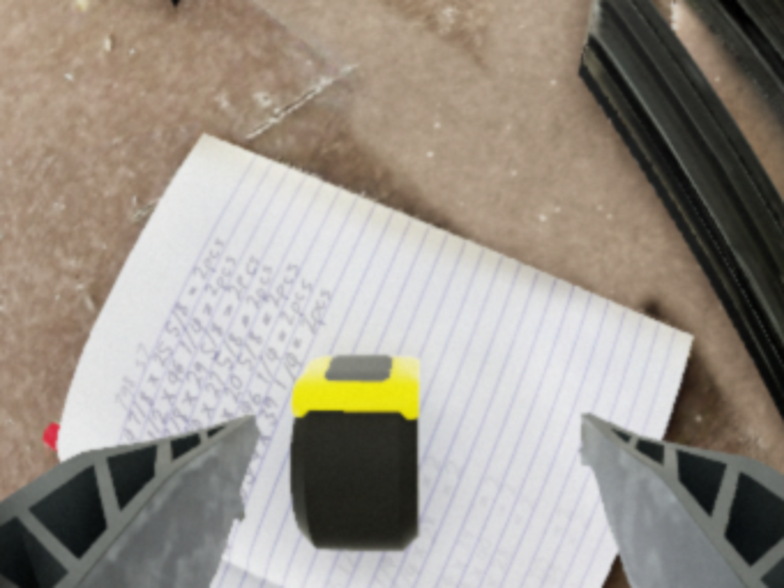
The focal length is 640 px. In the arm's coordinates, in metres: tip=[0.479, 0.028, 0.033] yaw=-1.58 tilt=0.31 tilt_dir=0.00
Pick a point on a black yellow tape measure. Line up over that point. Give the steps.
Black yellow tape measure: at (358, 462)
Where the gripper would land: (424, 404)
Error right in the picture ≈ -0.017 m
Error up in the picture ≈ -0.011 m
Picture right, in the arm's axes = (cos(yaw), sin(yaw)) = (cos(-1.58), sin(-1.58)) = (-0.009, -1.000)
Picture up, in the arm's axes = (-sin(yaw), cos(yaw)) = (1.000, -0.009)
Move = error right × picture right + error up × picture up = -0.017 × (-0.009, -1.000) + (-0.011) × (1.000, -0.009) = (-0.011, 0.017) m
Goal = tip + move = (0.479, 0.028) + (-0.011, 0.017) = (0.468, 0.045) m
Distance to move = √((-0.011)² + 0.017²) = 0.02025 m
Lined up before moving (within 0.02 m)? 0.02025 ≥ 0.02, so no
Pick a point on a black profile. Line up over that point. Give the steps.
Black profile: at (778, 323)
Where the gripper would land: (424, 404)
Error right in the picture ≈ 0.141 m
Error up in the picture ≈ 0.025 m
Picture right, in the arm's axes = (cos(yaw), sin(yaw)) = (cos(-1.58), sin(-1.58)) = (-0.009, -1.000)
Picture up, in the arm's axes = (-sin(yaw), cos(yaw)) = (1.000, -0.009)
Move = error right × picture right + error up × picture up = 0.141 × (-0.009, -1.000) + 0.025 × (1.000, -0.009) = (0.024, -0.141) m
Goal = tip + move = (0.479, 0.028) + (0.024, -0.141) = (0.503, -0.113) m
Distance to move = √(0.024² + (-0.141)²) = 0.143 m
Lined up before moving (within 0.02 m)? 0.143 ≥ 0.02, so no
